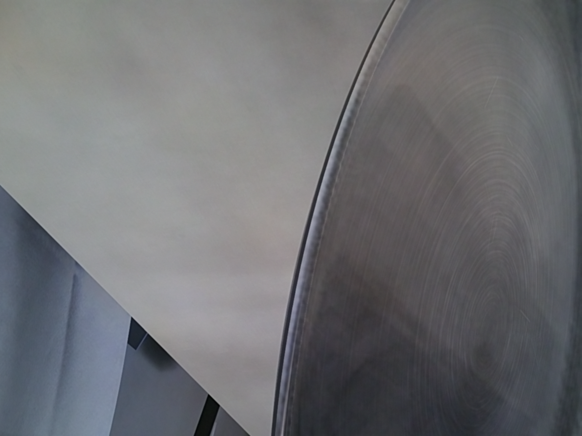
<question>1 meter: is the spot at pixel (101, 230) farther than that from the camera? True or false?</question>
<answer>false</answer>
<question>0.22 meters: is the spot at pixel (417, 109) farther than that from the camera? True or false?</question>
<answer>false</answer>
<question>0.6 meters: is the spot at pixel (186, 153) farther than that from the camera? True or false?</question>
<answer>false</answer>
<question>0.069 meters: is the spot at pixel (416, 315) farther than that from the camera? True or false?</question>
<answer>true</answer>
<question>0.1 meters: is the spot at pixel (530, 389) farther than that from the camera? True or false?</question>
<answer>true</answer>
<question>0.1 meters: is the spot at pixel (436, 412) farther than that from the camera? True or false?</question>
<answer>true</answer>
